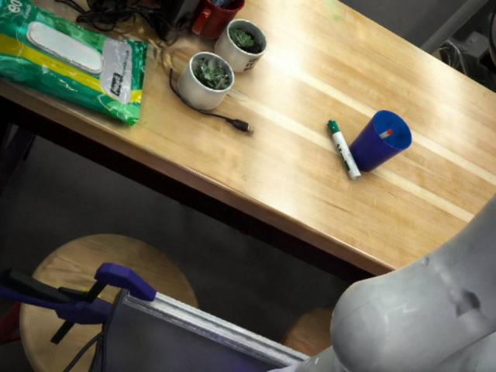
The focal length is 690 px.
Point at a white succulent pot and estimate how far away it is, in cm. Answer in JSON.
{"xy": [218, 78], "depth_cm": 111.9}
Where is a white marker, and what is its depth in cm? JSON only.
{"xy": [349, 163], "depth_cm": 122.4}
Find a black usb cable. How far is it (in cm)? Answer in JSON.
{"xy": [246, 128], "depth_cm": 115.9}
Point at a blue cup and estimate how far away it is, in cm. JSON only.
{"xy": [370, 158], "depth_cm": 121.3}
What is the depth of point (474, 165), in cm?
141.5
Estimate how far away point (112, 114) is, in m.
1.030
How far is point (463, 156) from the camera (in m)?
1.413
